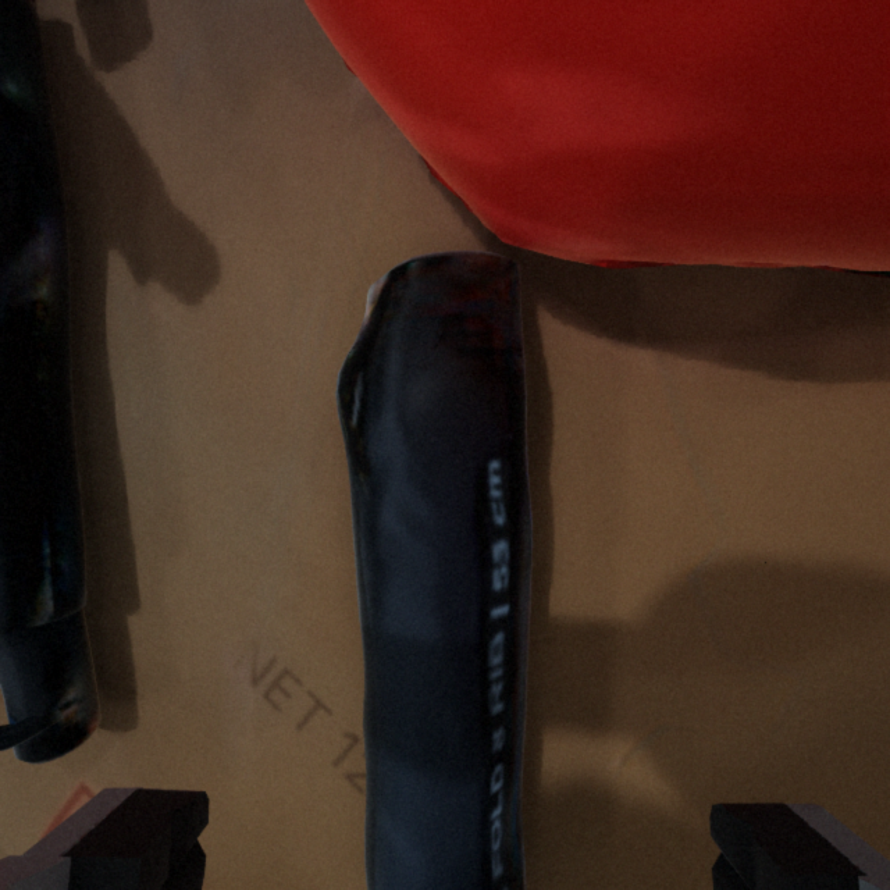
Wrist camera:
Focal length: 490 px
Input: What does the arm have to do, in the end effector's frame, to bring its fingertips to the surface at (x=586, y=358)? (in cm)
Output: 5 to the right, then 10 up, then 8 forward
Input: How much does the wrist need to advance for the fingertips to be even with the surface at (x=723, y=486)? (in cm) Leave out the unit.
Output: 8
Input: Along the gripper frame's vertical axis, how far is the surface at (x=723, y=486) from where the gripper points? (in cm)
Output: 6 up
